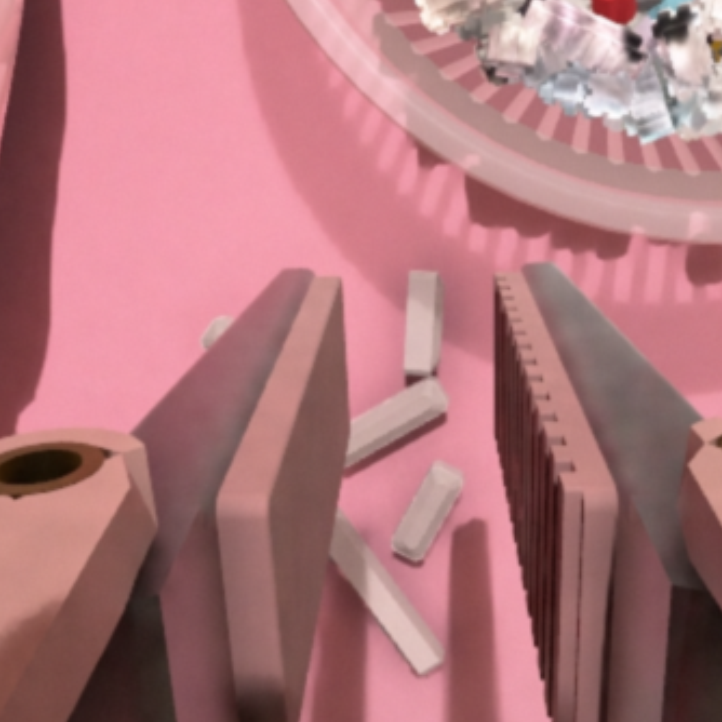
1. Say whether the small brick near (424, 303) sits closer to the lens than the point at (11, 604) does. Answer yes or no.
no
2. Quick one: depth of the point at (251, 344)? Measure in millimetres.
81 millimeters
3. Is the point at (584, 651) located more distant from the camera compared to the point at (63, 653)? Answer yes or no.
yes
4. From where this photo was taken, how far away is the point at (589, 411)? Measure in millimetres.
65 millimeters
